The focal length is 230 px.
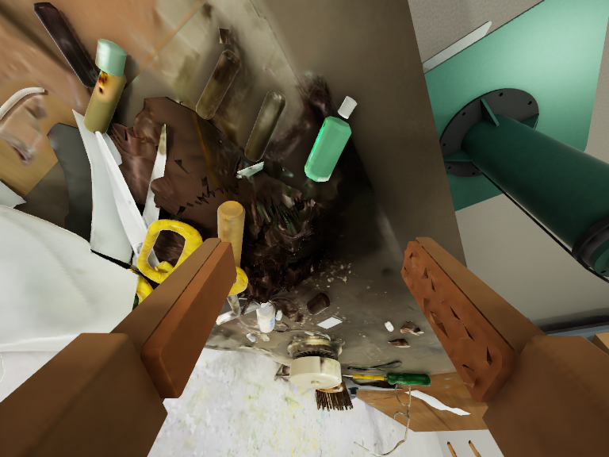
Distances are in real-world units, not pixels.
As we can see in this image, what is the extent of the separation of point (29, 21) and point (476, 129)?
2.668ft

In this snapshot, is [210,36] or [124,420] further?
[210,36]

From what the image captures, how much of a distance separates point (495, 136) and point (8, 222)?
0.83 meters

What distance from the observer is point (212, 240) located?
6.4cm

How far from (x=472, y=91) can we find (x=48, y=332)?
911 millimetres

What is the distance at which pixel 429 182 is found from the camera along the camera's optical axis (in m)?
0.22

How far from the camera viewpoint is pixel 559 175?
1.349 ft

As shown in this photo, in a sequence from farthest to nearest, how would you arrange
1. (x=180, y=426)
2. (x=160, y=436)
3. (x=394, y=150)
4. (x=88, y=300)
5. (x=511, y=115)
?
(x=511, y=115), (x=180, y=426), (x=160, y=436), (x=88, y=300), (x=394, y=150)

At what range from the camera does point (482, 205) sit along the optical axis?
1113 millimetres

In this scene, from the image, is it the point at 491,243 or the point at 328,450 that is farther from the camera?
the point at 491,243

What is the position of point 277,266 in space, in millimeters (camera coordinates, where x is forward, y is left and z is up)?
(296, 35, -51)

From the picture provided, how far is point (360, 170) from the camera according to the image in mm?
213

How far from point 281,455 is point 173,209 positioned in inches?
23.67

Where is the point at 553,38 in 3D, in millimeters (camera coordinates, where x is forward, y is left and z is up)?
(515, -569, 433)

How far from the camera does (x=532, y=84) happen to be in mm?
574

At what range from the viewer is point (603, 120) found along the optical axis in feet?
2.76

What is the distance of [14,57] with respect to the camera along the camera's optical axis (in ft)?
0.55
